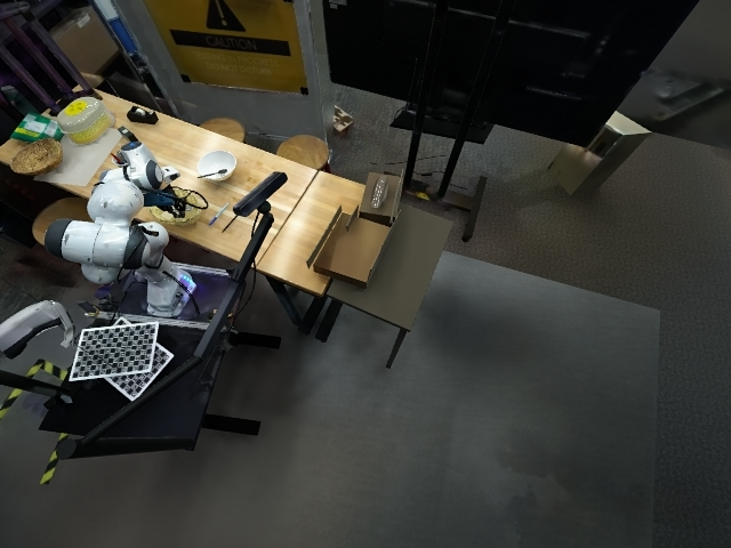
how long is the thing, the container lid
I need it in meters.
It measures roughly 0.24 m.
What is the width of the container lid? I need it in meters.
0.15 m wide.
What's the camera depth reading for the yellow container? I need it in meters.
It's 1.72 m away.
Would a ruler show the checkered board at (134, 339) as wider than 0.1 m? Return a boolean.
true
